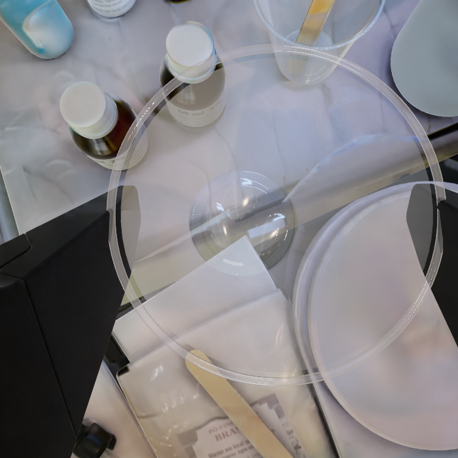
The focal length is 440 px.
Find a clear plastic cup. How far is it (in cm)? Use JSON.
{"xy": [232, 230], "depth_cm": 18.0}
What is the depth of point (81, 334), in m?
0.080
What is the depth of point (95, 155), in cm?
26.9
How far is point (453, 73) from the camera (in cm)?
25.4
